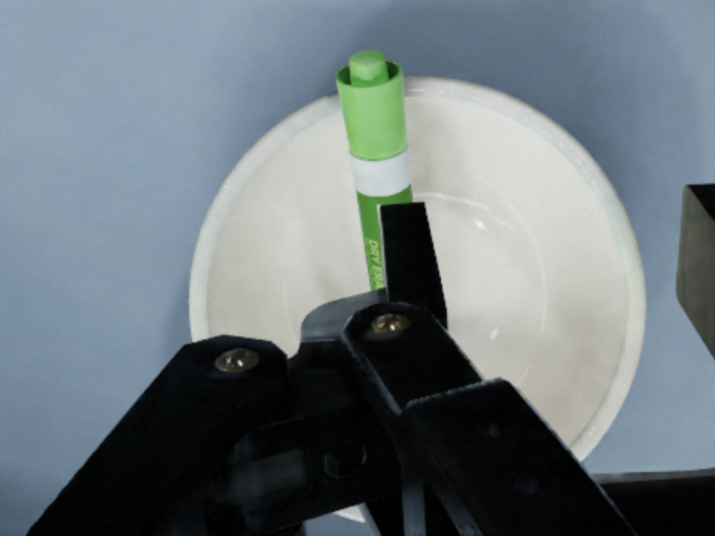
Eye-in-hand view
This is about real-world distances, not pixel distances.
What is the Euclidean distance between point [309, 157] and point [203, 23]?

2.6 inches.

is the camera less than 9 inches away from point [498, 445]

Yes.

Guess how far point [711, 280] is from the lens.

6.1 inches.

Can you tell how far point [580, 151] is from the camera?

11.3 inches.

Compute the depth of point [216, 332] in camera coordinates.

12.1 inches.

